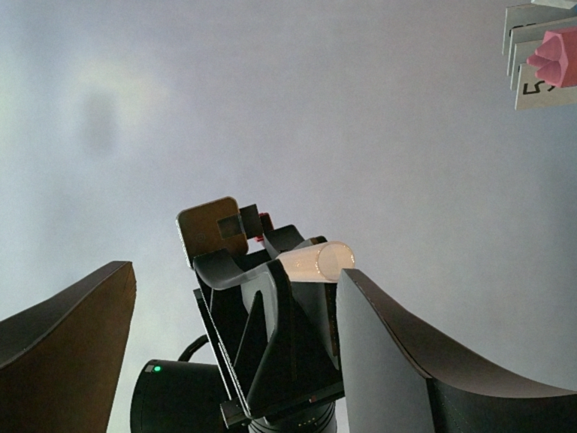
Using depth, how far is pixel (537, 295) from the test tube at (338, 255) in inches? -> 23.4 in
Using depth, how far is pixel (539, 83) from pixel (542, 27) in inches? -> 2.1 in
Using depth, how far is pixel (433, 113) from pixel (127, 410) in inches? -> 22.8 in
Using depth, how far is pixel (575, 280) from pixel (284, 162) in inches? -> 15.5 in
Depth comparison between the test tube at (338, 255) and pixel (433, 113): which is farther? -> pixel (433, 113)
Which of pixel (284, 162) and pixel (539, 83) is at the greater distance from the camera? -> pixel (284, 162)
